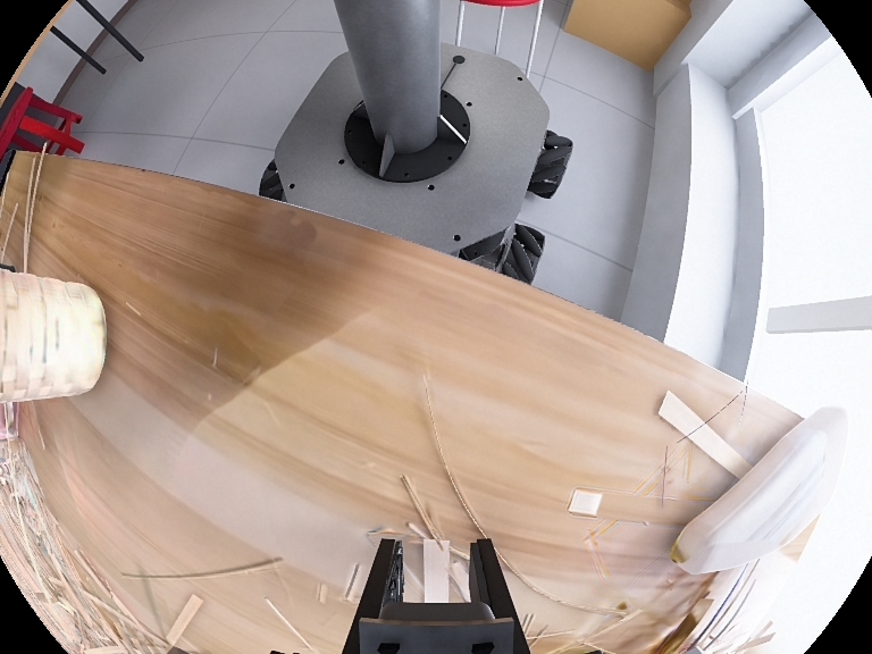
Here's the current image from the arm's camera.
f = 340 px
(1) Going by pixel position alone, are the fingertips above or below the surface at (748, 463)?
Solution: below
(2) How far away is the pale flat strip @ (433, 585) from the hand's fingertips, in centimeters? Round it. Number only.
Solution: 3
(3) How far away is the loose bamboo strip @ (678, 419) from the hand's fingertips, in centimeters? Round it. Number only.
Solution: 14
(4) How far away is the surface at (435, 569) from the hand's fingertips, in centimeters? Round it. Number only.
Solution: 2
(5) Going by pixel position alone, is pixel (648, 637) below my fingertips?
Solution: yes
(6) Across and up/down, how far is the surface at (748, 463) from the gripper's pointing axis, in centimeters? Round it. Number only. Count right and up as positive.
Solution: [21, 2]
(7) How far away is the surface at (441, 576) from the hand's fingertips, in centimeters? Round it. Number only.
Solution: 2
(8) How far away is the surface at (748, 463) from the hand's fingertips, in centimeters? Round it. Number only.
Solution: 21
